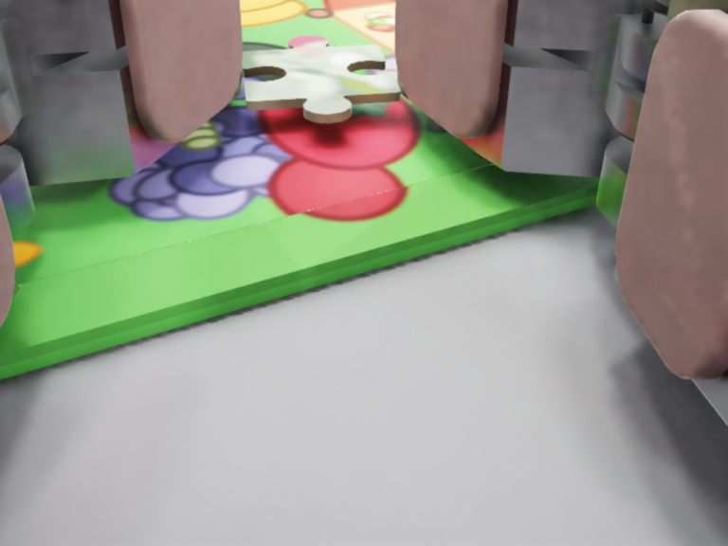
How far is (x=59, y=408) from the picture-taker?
0.089 m

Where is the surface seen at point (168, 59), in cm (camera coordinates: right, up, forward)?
(-2.7, 3.0, 10.9)

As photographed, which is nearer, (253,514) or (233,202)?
(253,514)

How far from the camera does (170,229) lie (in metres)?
0.114

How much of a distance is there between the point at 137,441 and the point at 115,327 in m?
0.016

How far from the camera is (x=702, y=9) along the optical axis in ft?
0.214

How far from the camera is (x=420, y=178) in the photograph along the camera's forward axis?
128 millimetres

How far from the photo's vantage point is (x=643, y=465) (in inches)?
3.30

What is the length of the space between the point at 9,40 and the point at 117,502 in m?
0.058

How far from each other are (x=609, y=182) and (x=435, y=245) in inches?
1.01

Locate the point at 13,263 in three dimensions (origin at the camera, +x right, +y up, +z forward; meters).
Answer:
(-0.036, 0.001, 0.080)

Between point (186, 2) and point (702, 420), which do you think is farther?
point (186, 2)

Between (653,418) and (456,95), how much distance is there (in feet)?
0.175

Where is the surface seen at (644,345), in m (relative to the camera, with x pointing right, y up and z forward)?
(0.035, -0.009, 0.099)

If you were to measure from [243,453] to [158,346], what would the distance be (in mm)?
21

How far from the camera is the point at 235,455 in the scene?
0.084 m

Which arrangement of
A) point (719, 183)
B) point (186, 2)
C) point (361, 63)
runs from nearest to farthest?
point (719, 183)
point (186, 2)
point (361, 63)

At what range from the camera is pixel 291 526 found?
0.253 ft

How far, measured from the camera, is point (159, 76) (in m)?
0.107

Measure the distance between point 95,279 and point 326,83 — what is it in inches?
2.33

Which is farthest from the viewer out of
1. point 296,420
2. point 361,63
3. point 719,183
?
point 361,63

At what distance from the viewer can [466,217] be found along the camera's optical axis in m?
0.115

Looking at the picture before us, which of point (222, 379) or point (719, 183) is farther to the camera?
point (222, 379)
